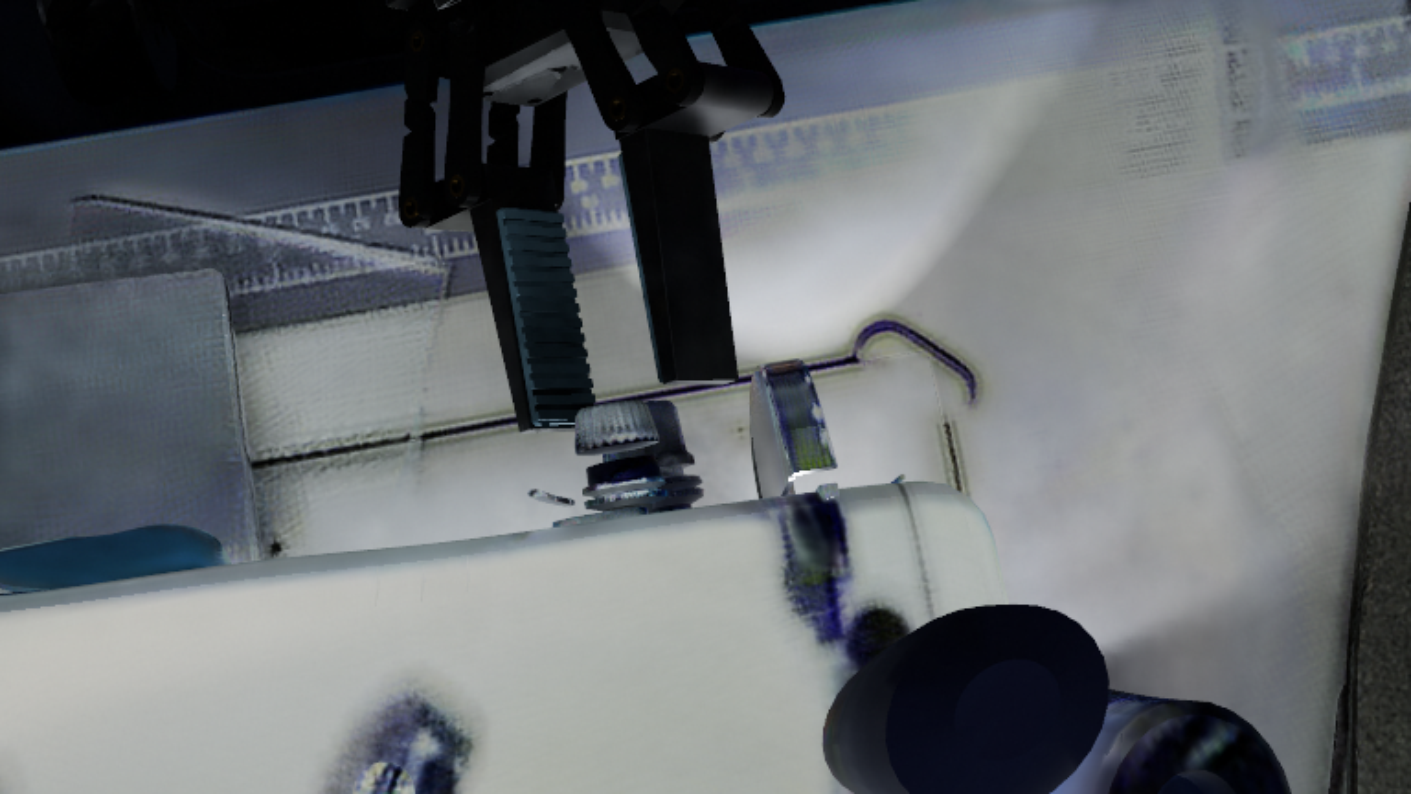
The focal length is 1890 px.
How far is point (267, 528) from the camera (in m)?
0.60
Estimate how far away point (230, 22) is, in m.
1.25
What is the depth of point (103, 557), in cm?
44.8
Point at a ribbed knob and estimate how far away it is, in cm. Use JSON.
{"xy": [599, 438], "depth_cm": 39.2}
